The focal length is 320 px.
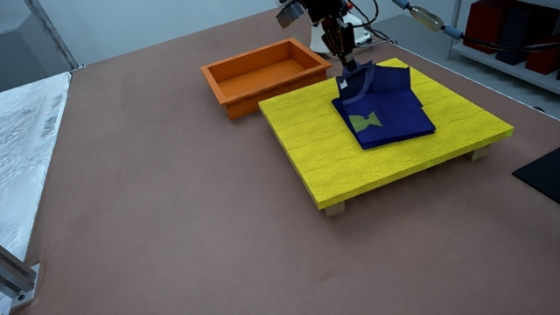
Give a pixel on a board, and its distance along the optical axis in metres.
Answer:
(320, 171), 0.610 metres

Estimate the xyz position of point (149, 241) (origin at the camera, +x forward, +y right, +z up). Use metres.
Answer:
(0.651, -0.269, -0.174)

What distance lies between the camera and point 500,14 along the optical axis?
198.9 cm

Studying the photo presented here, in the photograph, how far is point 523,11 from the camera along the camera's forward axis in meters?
1.856

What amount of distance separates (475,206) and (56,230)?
88.6cm

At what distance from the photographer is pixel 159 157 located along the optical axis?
86.6cm

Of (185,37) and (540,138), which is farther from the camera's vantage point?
(185,37)

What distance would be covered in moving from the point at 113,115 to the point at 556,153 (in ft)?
4.042

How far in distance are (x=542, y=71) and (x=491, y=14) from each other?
0.482m

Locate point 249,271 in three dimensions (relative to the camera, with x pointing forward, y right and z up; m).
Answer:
(0.563, -0.054, -0.204)

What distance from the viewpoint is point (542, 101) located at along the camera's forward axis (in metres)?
1.876

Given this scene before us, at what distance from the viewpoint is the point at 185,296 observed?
0.548m

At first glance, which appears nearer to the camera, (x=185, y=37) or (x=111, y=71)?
(x=111, y=71)

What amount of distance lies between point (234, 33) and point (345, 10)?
624 mm

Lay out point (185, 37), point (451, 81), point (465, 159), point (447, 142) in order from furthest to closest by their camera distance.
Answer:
point (185, 37)
point (451, 81)
point (465, 159)
point (447, 142)

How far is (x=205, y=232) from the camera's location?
0.646 metres

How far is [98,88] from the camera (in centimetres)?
128.5

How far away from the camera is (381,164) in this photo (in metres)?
0.597
